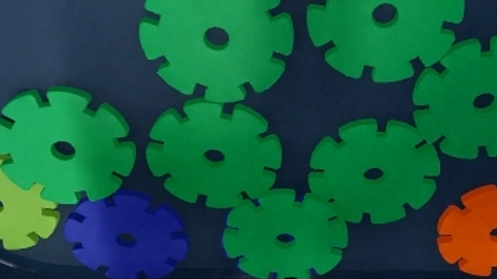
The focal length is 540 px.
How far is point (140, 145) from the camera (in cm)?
13.2
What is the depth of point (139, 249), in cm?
14.7
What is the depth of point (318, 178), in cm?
13.5
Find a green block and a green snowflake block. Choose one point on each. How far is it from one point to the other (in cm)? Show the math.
Green block: pixel (350, 201), depth: about 13.8 cm
Green snowflake block: pixel (183, 71), depth: about 11.9 cm
Gap in the image plane: about 5.1 cm
Depth gap = 13.8 - 11.9 = 1.9 cm
Distance = sqrt(gap in the image plane^2 + depth gap^2) = sqrt(5.1^2 + 1.9^2) = 5.4 cm
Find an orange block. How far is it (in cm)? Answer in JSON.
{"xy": [493, 250], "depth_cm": 14.7}
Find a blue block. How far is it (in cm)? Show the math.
Location: (164, 221)
Opposite edges: (76, 211), (183, 260)
Span in pixels = sqrt((183 - 76)^2 + (260 - 211)^2) = 118 px
Actual span: about 3.1 cm
Distance = focal length * actual span / span in pixels = 540 * 3.1 / 118 = 14.2 cm
